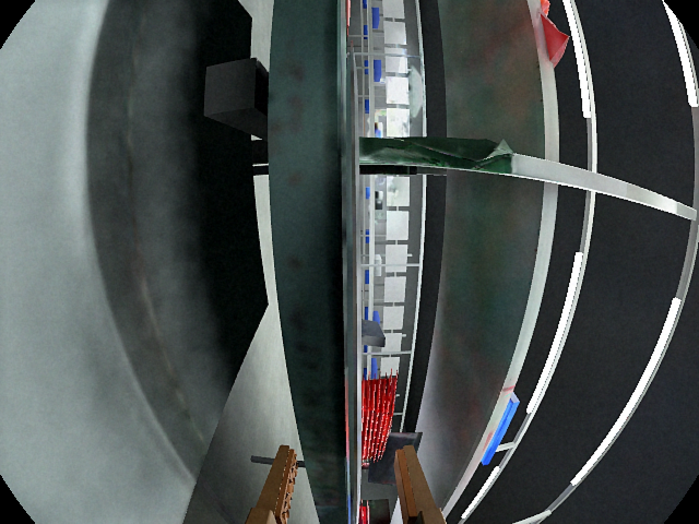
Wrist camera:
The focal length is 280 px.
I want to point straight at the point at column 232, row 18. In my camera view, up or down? up
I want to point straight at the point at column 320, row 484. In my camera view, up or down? down
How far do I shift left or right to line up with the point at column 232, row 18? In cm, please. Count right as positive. -13.2
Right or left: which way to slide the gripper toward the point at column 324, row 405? left
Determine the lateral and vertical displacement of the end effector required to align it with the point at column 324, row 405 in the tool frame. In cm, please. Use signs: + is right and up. (-1.4, -1.3)
